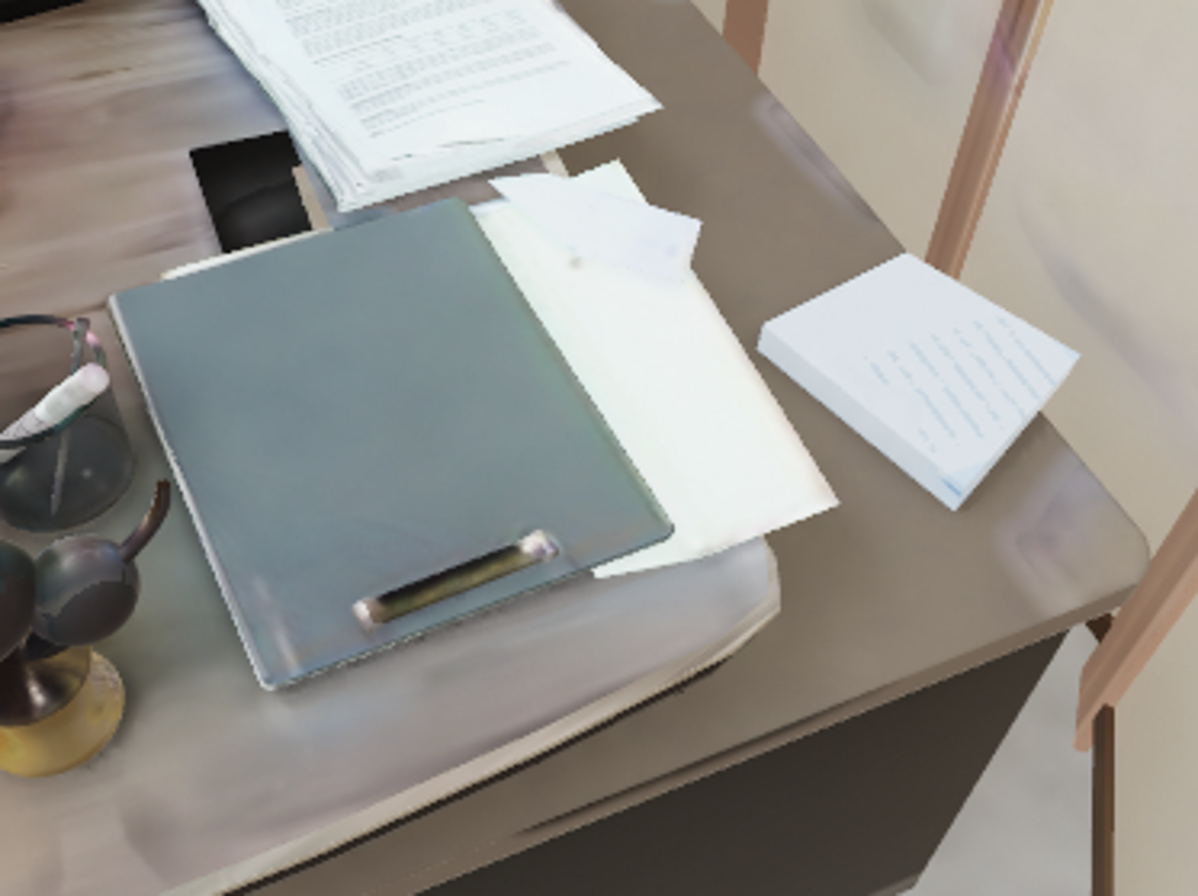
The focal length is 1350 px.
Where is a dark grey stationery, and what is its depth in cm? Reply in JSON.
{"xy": [422, 396], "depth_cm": 80.8}
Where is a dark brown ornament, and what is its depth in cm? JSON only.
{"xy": [1, 653], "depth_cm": 60.2}
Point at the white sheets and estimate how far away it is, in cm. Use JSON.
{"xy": [711, 480], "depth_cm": 78.7}
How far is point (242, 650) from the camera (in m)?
0.71
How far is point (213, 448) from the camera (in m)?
0.78
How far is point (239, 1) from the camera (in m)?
1.04
